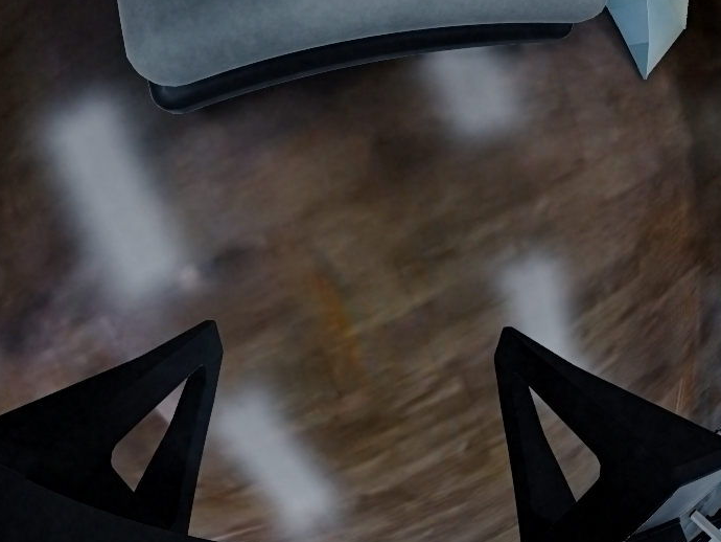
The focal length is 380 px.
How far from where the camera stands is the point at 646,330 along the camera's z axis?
25.46 inches

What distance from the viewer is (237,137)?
399 mm

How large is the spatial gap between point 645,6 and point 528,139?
32.3 cm

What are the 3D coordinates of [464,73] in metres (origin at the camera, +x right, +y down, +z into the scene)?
(0.133, -0.252, 0.432)

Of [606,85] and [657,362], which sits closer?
[606,85]

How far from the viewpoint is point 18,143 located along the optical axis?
329mm

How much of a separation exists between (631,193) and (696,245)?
31.4 cm

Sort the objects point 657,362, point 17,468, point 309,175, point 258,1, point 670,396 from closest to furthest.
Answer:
point 17,468 → point 258,1 → point 309,175 → point 657,362 → point 670,396

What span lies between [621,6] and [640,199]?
0.341 meters

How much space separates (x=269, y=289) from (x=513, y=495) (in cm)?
68.5

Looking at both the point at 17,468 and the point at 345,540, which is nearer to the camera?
the point at 17,468

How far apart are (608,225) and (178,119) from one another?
656 mm

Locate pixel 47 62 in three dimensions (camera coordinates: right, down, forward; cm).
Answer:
(-39.2, -25.8, 31.1)

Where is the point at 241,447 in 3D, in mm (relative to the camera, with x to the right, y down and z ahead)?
(-176, 262, 507)

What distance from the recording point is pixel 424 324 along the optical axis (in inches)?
20.22

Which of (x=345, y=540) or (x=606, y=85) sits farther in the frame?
(x=345, y=540)

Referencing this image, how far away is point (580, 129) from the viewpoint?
48.8 cm

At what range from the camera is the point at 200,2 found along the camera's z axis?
198 mm

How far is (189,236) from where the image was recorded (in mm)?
416

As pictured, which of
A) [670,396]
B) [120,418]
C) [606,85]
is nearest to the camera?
[120,418]

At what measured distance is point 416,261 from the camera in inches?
19.11

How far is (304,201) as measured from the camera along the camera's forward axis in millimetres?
435

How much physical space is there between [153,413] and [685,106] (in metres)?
1.110
